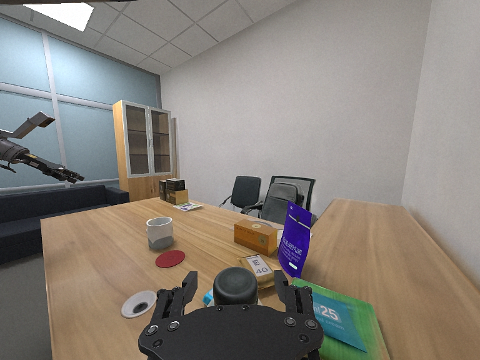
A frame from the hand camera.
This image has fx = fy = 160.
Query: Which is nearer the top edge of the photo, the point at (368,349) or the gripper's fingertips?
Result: The gripper's fingertips are nearer the top of the photo than the point at (368,349).
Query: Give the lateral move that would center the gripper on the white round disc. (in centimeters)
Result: The off-center distance of the white round disc from the gripper centerline is 23.7 cm left.
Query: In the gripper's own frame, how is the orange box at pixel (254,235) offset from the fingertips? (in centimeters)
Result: The fingertips will meet the orange box at pixel (254,235) after a gripper-frame move of 5.6 cm right, 6.9 cm down and 43.5 cm forward.
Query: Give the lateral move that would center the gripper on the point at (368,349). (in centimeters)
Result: The off-center distance of the point at (368,349) from the gripper centerline is 21.3 cm right.
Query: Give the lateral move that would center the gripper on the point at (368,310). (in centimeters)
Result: The off-center distance of the point at (368,310) from the gripper centerline is 26.6 cm right.
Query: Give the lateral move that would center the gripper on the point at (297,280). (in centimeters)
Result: The off-center distance of the point at (297,280) from the gripper centerline is 15.0 cm right.
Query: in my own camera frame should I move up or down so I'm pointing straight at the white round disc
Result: For the jaws to point directly at the white round disc, the camera frame direction is down.
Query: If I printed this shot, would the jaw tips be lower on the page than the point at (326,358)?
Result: No.
